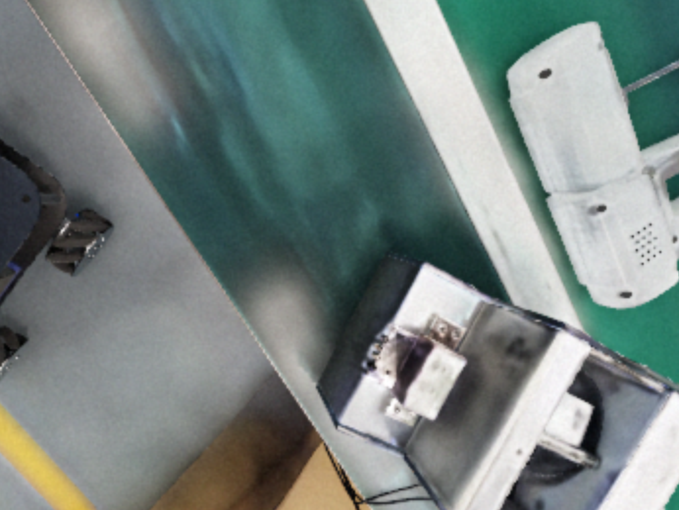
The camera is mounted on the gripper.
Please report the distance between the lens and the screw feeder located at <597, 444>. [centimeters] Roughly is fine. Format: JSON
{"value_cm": 28}
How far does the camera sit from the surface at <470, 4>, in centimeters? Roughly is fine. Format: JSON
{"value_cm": 36}
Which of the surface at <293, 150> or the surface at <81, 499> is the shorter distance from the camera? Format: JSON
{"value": "surface at <293, 150>"}
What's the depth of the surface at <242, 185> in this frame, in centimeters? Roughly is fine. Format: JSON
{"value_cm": 32}
